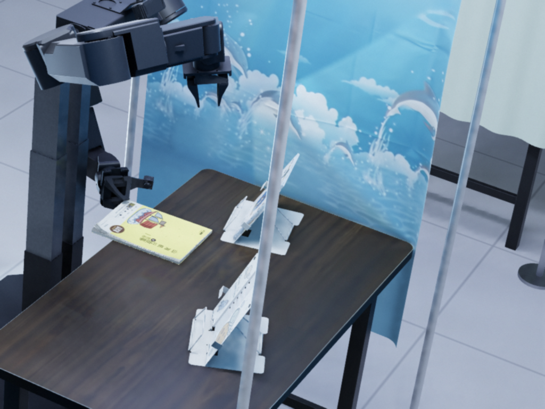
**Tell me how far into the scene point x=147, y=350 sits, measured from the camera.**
Approximately 3.30 meters.

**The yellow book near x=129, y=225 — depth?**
Approximately 3.70 meters.

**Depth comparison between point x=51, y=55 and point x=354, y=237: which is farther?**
Point x=354, y=237.

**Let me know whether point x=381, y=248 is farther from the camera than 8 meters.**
Nope.

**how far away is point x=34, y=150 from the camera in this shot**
Approximately 3.67 meters.

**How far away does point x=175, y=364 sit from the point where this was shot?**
Approximately 3.27 meters.

